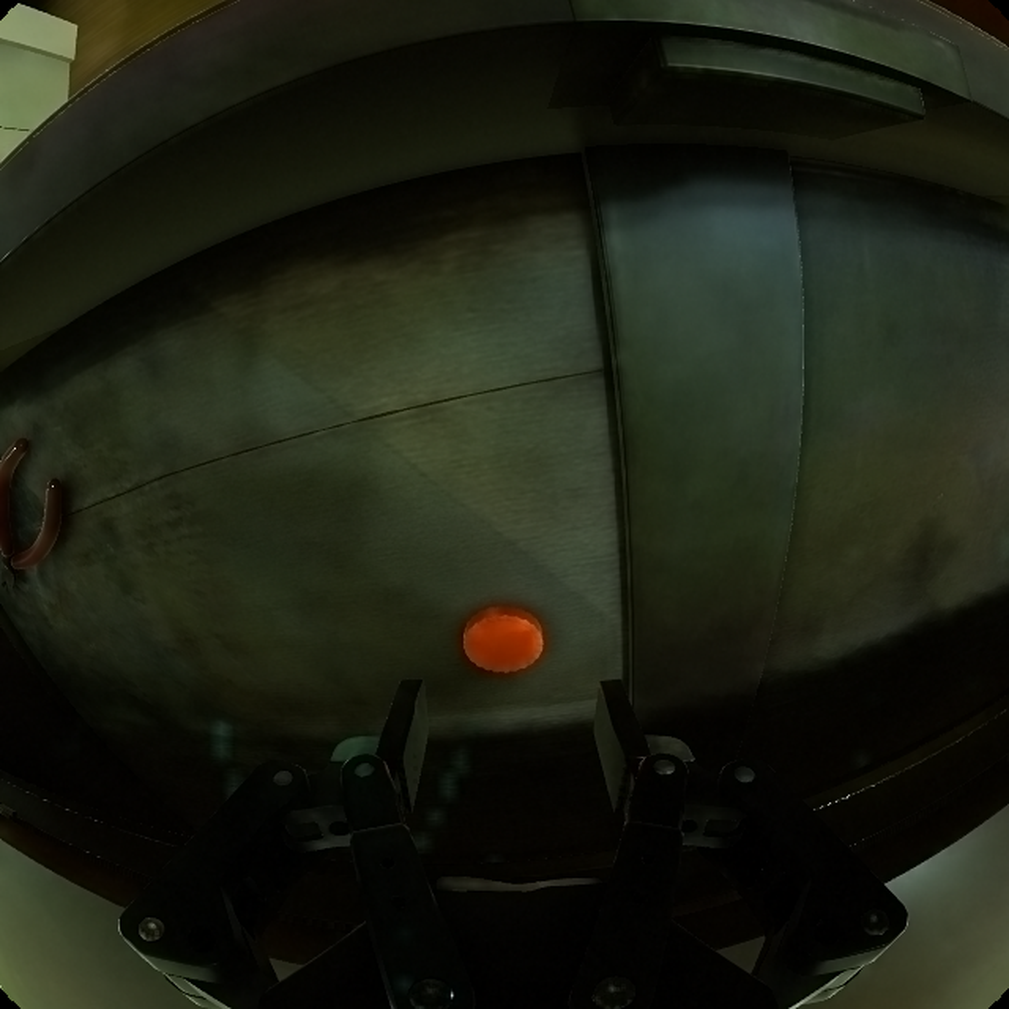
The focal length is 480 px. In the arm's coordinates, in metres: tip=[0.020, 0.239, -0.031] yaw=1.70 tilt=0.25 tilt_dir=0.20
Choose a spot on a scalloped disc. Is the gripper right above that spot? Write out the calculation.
Scalloped disc: at (516, 639)
Going straight down, the gripper lands at: (508, 616)
Offset right in the image: about 0.004 m
Offset up in the image: about -0.012 m
Image right, in the arm's axes = (cos(yaw), sin(yaw)) = (cos(1.70), sin(1.70)) = (-0.129, 0.992)
Image up, in the arm's axes = (-sin(yaw), cos(yaw)) = (-0.992, -0.129)
Move = offset right * image right + offset up * image up = 0.004 * (-0.129, 0.992) + (-0.012) * (-0.992, -0.129) = (0.011, 0.006) m
Goal = tip + move = (0.020, 0.239) + (0.011, 0.006) = (0.031, 0.245) m
Length of the move = sqrt(0.011^2 + 0.006^2) = 0.013 m
Lined up (within 0.02 m)? 0.013 < 0.02, so yes
